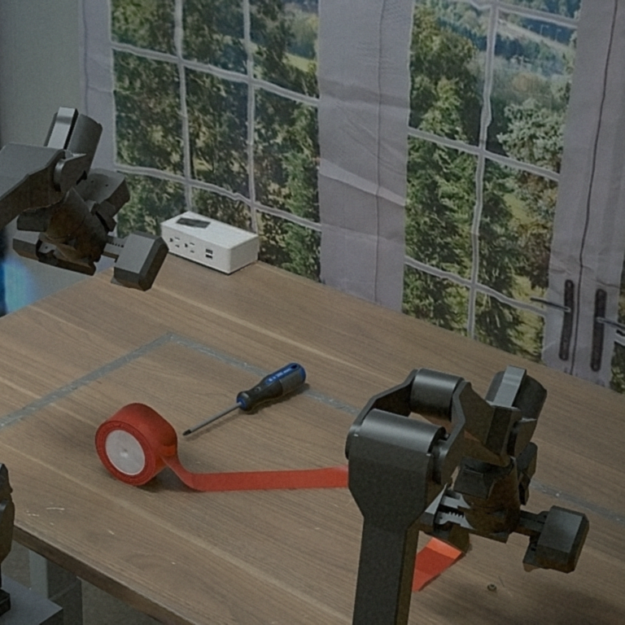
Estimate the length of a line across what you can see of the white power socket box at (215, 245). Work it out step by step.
Real span ~ 15.9 cm
Edges: (160, 226), (257, 260)
Apparent span = sqrt((257 - 160)**2 + (260 - 226)**2) = 103 px
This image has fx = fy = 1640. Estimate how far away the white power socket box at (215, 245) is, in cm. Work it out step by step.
Distance = focal length * real span / apparent span = 1640 * 15.9 / 103 = 253.2 cm
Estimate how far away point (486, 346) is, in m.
2.29
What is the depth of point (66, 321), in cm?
234.6
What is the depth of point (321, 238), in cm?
244.0
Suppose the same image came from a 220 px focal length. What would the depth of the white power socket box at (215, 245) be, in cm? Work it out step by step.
Distance = focal length * real span / apparent span = 220 * 15.9 / 103 = 34.0 cm
